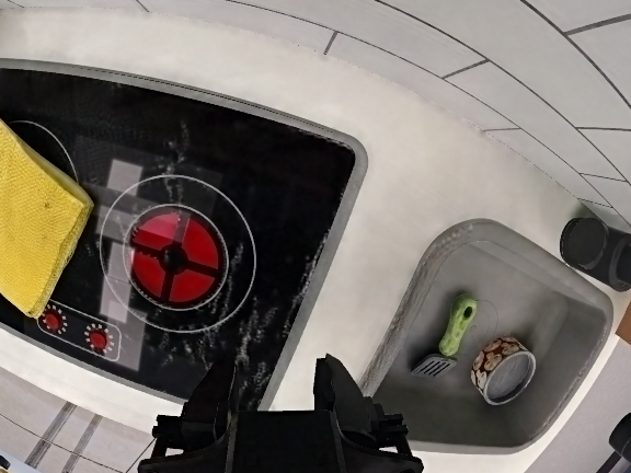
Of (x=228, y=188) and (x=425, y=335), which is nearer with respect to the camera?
(x=228, y=188)

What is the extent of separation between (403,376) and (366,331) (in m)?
0.125

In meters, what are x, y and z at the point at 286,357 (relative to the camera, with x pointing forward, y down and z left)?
(0.190, 0.072, 0.016)

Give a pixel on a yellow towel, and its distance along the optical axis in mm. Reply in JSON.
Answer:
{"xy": [9, 204], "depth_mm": 135}

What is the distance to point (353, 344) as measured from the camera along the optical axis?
0.648ft

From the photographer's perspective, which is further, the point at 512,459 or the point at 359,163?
the point at 512,459

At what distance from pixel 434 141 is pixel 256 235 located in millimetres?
110

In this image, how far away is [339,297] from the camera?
189mm

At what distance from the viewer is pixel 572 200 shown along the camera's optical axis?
7.61 inches

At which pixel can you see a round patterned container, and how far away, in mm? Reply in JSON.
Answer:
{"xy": [491, 378], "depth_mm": 277}

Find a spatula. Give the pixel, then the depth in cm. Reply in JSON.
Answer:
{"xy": [463, 303], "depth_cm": 25.9}

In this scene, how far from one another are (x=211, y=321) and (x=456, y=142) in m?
0.172

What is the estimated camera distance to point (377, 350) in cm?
19.9

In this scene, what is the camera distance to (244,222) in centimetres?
16.8

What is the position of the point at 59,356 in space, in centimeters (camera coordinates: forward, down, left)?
(17.3, 8.1, 17.7)

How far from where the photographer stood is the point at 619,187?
12.6 cm

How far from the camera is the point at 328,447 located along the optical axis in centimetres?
7.0

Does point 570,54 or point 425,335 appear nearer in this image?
point 570,54

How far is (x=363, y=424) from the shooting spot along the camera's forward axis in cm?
10.2

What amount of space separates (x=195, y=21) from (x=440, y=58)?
122 millimetres
